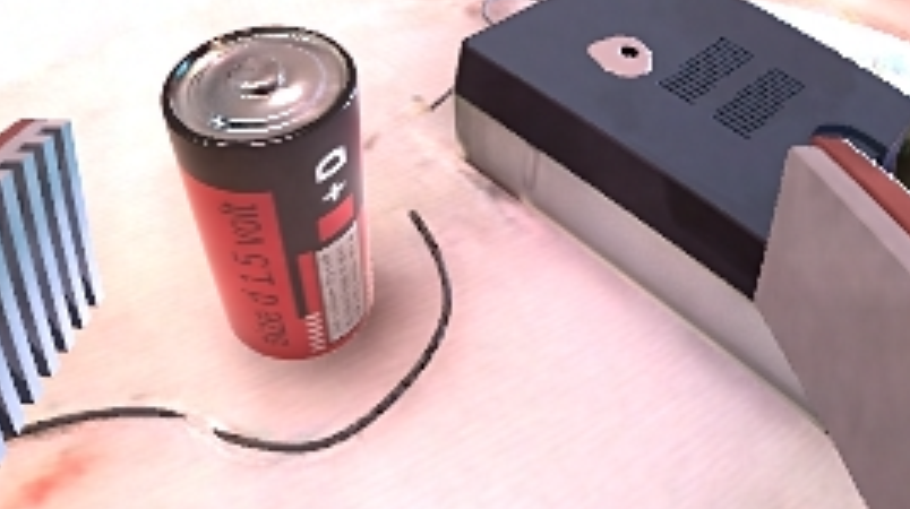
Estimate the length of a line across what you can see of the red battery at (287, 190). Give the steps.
Physical span ≈ 2.9 cm
Opposite edges: (194, 214), (363, 172)
Apparent span = √((363 − 194)² + (214 − 172)²) = 174 px
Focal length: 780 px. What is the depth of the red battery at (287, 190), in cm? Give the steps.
Distance = focal length × physical span ÷ apparent span = 780 × 2.9 ÷ 174 = 13.0 cm
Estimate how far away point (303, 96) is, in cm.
11.5
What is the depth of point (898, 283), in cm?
5.0
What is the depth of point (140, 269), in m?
0.164
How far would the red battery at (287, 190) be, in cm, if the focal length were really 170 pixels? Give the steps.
Distance = focal length × physical span ÷ apparent span = 170 × 2.9 ÷ 174 = 2.8 cm
